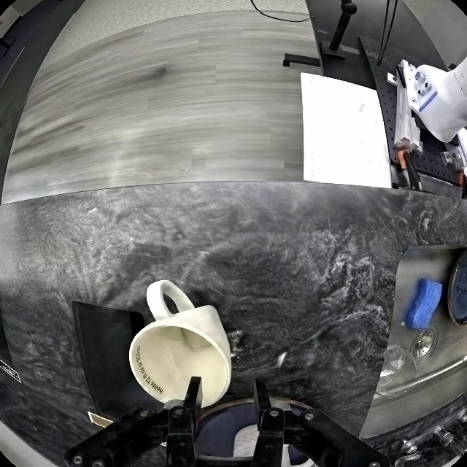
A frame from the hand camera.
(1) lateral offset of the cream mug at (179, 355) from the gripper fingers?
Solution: 62 mm to the left
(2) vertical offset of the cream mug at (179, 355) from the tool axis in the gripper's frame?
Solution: 32 mm down
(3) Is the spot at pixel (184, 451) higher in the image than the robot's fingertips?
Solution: no
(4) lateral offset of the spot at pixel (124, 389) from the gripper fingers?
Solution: 255 mm to the left
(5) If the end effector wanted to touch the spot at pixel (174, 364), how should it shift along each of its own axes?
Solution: 65 mm to the left; 35 mm down; 87 mm forward
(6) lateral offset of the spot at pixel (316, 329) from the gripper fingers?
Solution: 114 mm to the right
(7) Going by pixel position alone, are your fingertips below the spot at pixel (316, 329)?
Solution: yes
